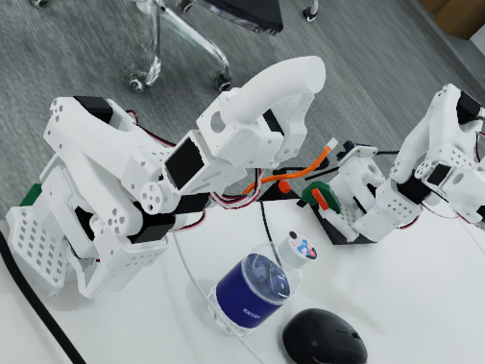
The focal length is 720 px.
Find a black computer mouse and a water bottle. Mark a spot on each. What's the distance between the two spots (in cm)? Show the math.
Black computer mouse: at (322, 343), depth ≈ 73.9 cm
Water bottle: at (232, 298), depth ≈ 69.3 cm
Offset across the image ≈ 10.8 cm
Depth offset = 73.9 - 69.3 = 4.6 cm
Straight-line distance = √(offset across the image² + depth offset²) = √(10.8² + 4.6²) = 11.7 cm
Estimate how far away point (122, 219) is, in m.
0.554
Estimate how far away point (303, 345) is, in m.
0.732
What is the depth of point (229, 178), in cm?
51.8
